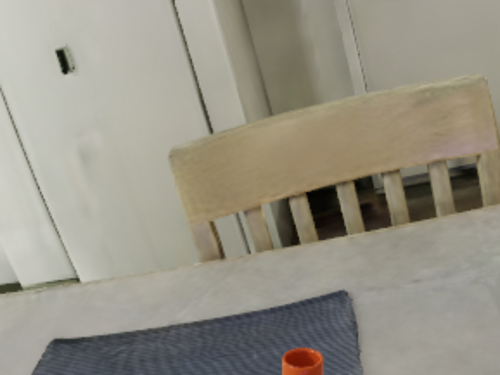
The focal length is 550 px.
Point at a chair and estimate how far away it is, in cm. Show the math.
Location: (426, 128)
Opposite edges: (180, 199), (497, 136)
Span in the image = sqrt((497 - 180)^2 + (199 - 136)^2) = 323 px
Physical span: about 41.0 cm
Distance = focal length * physical span / span in the image = 550 * 41.0 / 323 = 69.8 cm
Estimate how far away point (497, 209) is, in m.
0.577
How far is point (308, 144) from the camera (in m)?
0.681
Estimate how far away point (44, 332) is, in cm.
58.4
